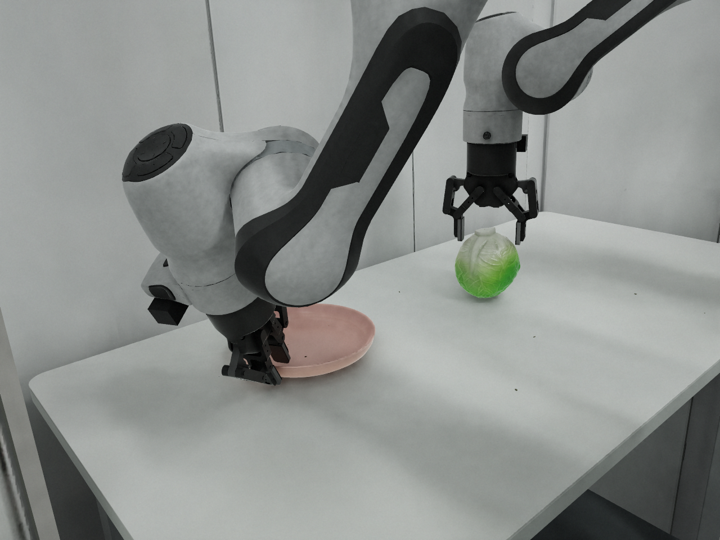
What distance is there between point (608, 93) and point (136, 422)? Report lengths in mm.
1169
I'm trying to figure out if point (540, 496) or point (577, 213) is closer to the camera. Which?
point (540, 496)
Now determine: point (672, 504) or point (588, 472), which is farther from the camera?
point (672, 504)
